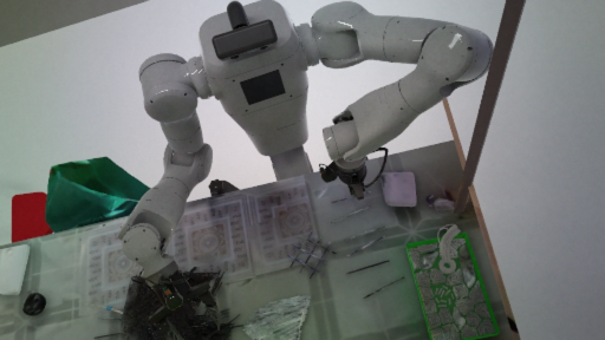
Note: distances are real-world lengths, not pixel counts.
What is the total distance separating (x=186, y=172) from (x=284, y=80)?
37.1cm

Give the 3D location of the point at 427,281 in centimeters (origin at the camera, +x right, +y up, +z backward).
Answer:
(30.8, -27.6, -128.5)

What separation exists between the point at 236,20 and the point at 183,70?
189 millimetres

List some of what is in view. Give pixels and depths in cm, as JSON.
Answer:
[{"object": "pale purple block", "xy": [392, 185], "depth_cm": 141.9}, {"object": "green tray", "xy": [480, 279], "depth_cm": 125.6}]

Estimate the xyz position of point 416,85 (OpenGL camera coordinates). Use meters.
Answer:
(0.220, 0.163, -1.002)

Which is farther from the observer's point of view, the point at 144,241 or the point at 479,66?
the point at 144,241

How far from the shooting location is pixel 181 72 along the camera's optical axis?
111.8 centimetres

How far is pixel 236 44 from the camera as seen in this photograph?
0.998 m

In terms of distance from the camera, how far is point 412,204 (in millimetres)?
1387

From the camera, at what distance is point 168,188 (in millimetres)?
1251

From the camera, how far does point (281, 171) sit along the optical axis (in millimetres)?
1530

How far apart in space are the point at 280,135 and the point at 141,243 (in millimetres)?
441

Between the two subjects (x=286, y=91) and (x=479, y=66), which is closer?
(x=479, y=66)

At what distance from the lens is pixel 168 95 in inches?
42.90

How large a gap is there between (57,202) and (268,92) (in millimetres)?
949

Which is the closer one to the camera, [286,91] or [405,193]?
[286,91]

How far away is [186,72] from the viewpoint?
3.667 ft

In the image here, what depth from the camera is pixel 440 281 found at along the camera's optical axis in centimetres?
128.0
